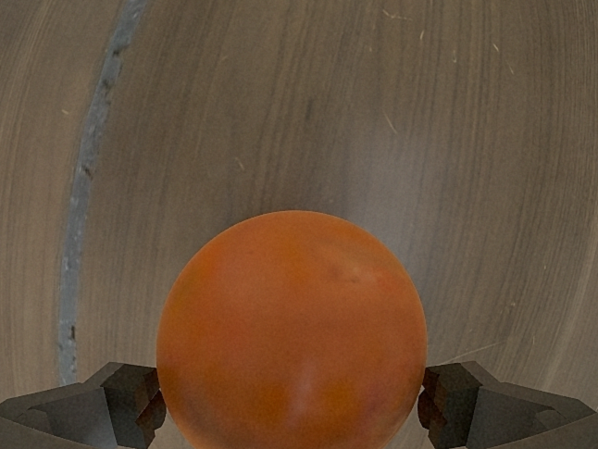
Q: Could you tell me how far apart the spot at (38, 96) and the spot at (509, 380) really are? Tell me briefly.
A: Straight line: 39.3 cm.
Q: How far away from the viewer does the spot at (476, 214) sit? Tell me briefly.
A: Around 19.1 cm.
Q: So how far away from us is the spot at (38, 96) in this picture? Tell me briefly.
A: 19.4 cm or so.
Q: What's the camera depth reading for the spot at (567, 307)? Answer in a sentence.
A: I'd estimate 19.2 cm.
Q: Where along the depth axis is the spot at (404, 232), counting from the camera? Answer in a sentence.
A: It's about 19.2 cm away.
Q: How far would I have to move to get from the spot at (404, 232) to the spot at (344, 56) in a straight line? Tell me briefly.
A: approx 10.8 cm
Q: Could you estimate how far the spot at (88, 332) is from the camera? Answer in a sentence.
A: The depth is 20.2 cm.
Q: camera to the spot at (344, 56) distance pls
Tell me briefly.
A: Somewhere near 18.7 cm.
